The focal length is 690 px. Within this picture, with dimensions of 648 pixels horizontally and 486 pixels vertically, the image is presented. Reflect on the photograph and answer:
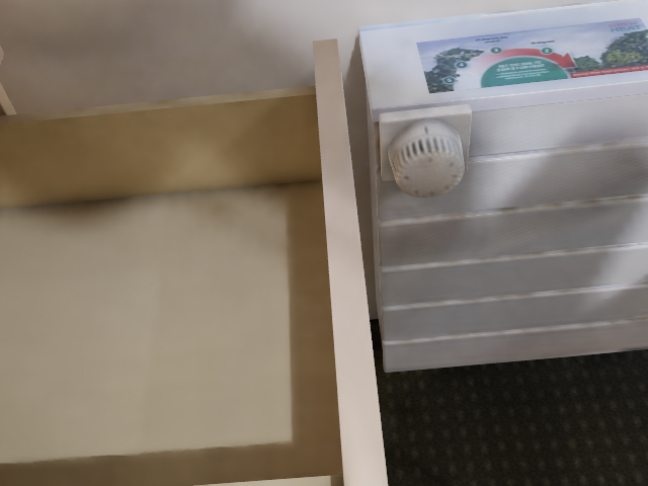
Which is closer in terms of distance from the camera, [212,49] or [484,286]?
[212,49]

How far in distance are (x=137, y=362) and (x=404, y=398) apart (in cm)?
62.8

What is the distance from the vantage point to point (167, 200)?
62.6cm

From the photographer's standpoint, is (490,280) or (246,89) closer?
(246,89)

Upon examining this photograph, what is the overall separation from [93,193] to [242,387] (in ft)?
0.815

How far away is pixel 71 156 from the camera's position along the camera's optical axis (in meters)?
0.593

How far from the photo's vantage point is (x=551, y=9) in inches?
26.27

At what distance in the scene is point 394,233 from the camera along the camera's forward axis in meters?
0.712

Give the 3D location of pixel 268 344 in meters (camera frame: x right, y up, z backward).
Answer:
(-0.041, -0.076, -0.520)

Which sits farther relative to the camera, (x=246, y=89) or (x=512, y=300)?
(x=512, y=300)

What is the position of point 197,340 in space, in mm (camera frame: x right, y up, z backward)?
(-96, -74, -527)

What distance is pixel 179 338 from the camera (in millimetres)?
529

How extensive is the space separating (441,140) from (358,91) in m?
0.184

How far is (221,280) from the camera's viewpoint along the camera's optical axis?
562 mm

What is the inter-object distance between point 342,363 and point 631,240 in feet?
1.623

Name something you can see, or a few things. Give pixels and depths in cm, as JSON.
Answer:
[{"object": "colourful label", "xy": [510, 68], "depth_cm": 60.8}, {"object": "thermostat knob", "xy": [439, 155], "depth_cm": 57.2}]

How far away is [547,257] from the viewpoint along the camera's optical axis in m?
0.756

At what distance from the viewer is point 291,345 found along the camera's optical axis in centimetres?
51.8
